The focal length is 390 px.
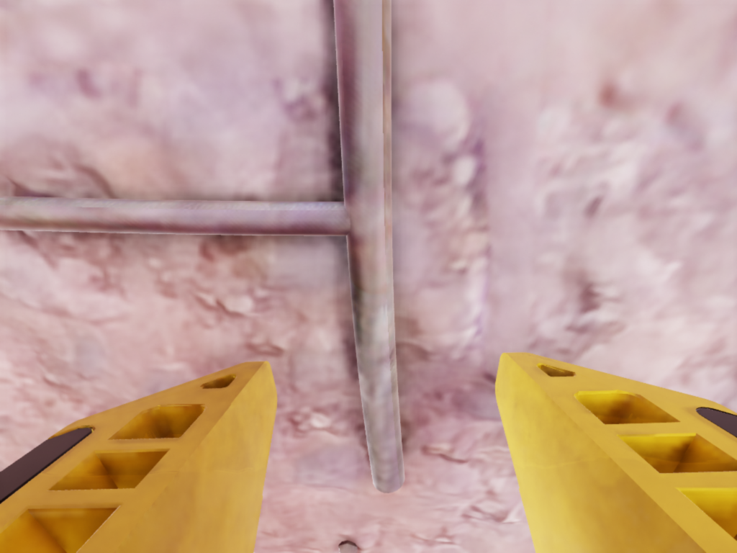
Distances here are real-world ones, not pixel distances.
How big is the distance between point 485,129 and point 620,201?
0.123 ft

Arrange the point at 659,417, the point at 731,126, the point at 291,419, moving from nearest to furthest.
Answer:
the point at 659,417, the point at 731,126, the point at 291,419

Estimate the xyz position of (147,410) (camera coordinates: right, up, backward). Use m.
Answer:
(-0.039, -0.023, -0.069)

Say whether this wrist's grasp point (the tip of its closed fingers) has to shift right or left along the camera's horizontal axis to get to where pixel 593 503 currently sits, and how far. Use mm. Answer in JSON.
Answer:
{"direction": "right", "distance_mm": 28}

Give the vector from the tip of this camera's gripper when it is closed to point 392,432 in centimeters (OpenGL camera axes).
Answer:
(0.3, -2.1, -1.8)

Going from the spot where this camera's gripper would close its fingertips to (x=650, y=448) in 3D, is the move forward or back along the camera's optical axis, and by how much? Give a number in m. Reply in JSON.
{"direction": "back", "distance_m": 0.036}

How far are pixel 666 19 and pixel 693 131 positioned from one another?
24mm

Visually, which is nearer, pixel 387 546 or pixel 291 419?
pixel 291 419

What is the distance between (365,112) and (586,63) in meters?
0.05

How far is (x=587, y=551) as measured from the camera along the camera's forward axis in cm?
5.8

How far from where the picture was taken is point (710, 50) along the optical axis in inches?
3.14

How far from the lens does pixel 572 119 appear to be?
3.36 inches

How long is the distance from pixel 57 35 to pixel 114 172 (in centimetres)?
2.7

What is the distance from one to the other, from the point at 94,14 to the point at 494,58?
0.08m

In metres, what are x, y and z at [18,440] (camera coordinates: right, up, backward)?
(-0.116, -0.054, -0.130)

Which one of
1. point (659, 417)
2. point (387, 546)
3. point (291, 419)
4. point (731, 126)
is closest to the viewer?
point (659, 417)

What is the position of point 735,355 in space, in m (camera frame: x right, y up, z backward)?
(0.104, -0.022, -0.112)

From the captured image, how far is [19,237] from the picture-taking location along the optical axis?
0.10 meters

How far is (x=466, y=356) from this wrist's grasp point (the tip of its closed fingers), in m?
0.03

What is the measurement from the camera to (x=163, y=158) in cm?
8.8

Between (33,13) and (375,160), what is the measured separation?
0.07m

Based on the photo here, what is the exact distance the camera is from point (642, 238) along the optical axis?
9.6 cm

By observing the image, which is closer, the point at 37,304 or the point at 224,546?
the point at 224,546

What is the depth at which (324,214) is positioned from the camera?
84mm

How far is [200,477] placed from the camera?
58 millimetres

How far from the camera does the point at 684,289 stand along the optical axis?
103 millimetres

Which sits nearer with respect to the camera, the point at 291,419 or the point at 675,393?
the point at 675,393
